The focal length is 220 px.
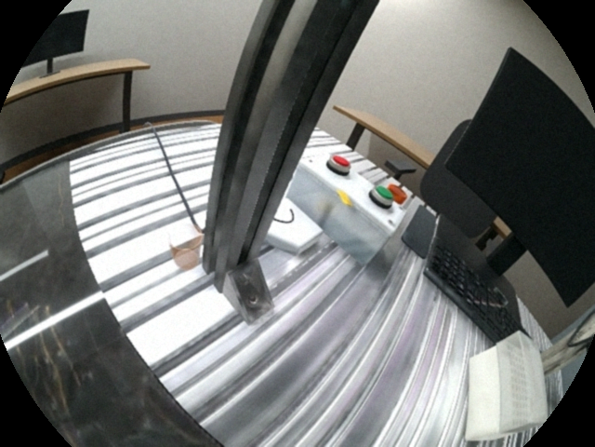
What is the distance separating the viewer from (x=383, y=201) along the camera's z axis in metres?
0.226

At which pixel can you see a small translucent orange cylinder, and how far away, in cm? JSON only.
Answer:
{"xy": [184, 247], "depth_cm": 17.9}

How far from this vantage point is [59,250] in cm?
11.6

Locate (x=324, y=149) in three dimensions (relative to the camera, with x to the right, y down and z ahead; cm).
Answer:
(6.4, -17.2, 48.7)

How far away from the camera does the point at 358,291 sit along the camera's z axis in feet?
0.715

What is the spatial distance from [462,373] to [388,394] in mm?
141

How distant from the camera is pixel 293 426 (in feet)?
0.346

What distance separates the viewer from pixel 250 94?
8.3cm

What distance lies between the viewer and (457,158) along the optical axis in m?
0.352

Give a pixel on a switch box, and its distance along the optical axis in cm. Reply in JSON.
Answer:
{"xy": [319, 182], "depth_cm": 24.3}

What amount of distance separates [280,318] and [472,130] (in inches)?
18.50

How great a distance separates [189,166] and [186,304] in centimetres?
20.1

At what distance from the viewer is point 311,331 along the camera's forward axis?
0.553 feet

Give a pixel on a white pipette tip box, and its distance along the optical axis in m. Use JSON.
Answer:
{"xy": [493, 373], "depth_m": 0.131}

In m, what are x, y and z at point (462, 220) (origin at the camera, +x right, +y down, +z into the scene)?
(0.851, -0.017, 0.905)

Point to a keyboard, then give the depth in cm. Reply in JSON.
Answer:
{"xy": [462, 283], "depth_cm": 26.1}

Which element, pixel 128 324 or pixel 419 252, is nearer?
pixel 128 324

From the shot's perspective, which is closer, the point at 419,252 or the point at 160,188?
the point at 160,188

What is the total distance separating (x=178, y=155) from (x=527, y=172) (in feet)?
2.101

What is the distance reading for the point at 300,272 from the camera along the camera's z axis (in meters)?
0.227

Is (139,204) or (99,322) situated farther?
(139,204)
